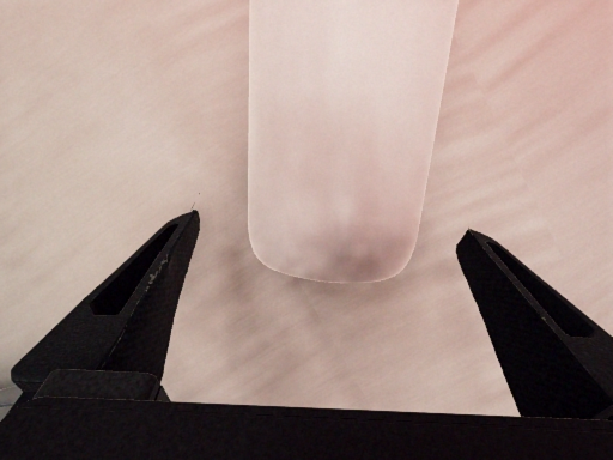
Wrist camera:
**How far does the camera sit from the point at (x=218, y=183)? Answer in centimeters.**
Close to 16.3 cm.

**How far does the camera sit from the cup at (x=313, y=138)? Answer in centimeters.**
Close to 9.2 cm.

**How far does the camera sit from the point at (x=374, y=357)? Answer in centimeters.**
Close to 17.2 cm.

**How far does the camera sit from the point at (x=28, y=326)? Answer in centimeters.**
Close to 17.0 cm.

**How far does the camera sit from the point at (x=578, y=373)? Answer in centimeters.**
Close to 6.8 cm.

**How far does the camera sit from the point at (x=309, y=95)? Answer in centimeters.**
Close to 9.1 cm.

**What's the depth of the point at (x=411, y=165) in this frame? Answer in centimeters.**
I'd estimate 9.9 cm.

